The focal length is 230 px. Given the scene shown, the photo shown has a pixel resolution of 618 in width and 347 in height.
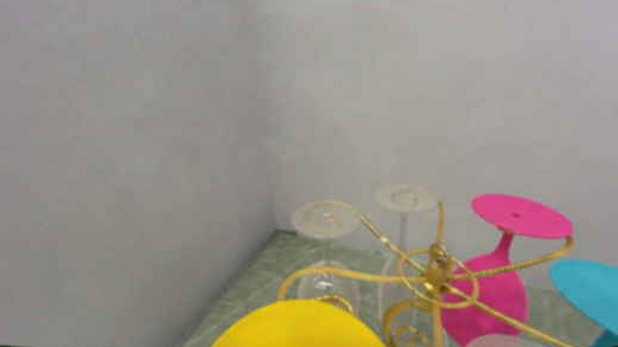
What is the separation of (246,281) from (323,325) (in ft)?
1.775

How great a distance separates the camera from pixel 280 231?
2.400ft

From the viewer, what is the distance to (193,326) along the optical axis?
464 mm

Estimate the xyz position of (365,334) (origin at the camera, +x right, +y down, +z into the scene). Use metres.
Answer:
(0.023, 0.067, 0.089)

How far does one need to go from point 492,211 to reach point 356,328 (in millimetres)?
210

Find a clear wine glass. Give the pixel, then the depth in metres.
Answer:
[322,223], 0.217 metres

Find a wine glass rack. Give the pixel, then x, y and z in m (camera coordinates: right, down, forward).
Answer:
[434, 287], at (0.098, 0.092, 0.172)

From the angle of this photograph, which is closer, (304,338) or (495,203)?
(304,338)

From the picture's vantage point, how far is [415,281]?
7.01 inches

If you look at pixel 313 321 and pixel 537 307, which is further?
pixel 537 307

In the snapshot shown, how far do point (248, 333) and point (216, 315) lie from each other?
497 mm

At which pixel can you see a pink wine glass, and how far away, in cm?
(549, 224), 19.8 cm

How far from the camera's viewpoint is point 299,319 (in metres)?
0.095

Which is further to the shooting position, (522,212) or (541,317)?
(541,317)

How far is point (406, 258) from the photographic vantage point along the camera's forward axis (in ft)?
0.655

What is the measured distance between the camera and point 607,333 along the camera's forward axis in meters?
0.135

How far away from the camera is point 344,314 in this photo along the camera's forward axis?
96 mm

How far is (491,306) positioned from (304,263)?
0.445 m

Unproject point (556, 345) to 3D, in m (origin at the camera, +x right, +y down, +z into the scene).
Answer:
(0.141, 0.101, 0.123)

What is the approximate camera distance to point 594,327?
415mm
